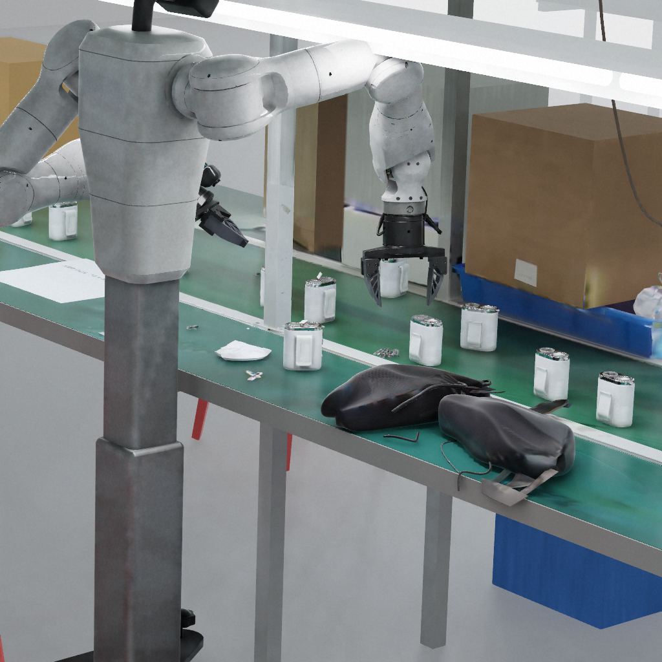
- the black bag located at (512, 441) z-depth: 3.8 m
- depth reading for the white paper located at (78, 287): 4.9 m
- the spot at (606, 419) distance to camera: 4.1 m
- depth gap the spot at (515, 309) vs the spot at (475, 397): 0.8 m
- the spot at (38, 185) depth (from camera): 4.3 m
